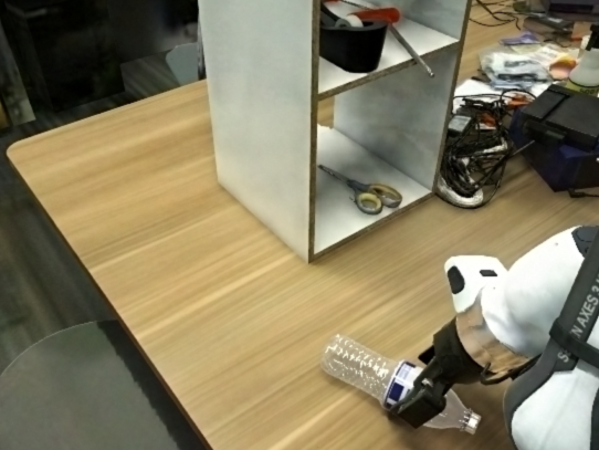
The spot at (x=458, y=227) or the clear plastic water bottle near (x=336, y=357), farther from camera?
The spot at (x=458, y=227)
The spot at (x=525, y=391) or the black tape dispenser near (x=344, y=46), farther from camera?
The black tape dispenser near (x=344, y=46)
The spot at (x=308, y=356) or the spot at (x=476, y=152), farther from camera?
The spot at (x=476, y=152)
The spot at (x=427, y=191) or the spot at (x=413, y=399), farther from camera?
The spot at (x=427, y=191)
